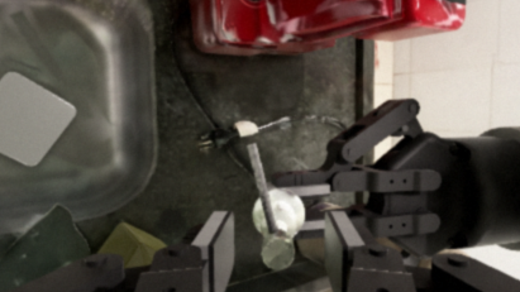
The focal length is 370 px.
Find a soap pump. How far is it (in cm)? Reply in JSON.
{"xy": [276, 211], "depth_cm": 17.9}
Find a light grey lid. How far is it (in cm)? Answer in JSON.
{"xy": [22, 137], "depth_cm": 53.1}
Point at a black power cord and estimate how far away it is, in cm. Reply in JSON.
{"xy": [216, 135], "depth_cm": 53.2}
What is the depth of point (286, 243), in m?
0.14
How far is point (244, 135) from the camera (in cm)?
56.3
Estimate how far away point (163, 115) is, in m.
0.51
